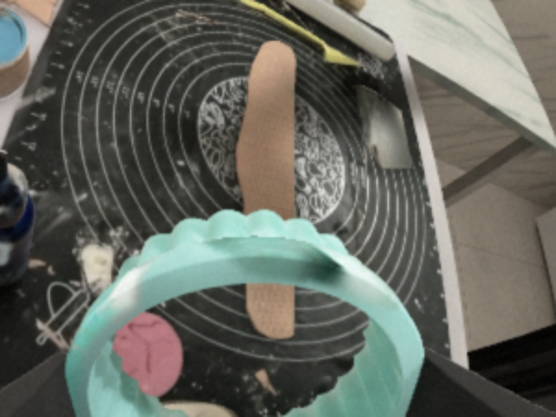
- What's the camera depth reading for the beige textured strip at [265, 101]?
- approximately 15.8 inches
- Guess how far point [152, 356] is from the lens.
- approximately 10.0 inches
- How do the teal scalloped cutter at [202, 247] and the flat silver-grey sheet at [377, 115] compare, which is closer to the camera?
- the teal scalloped cutter
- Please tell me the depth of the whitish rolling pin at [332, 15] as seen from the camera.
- approximately 19.5 inches
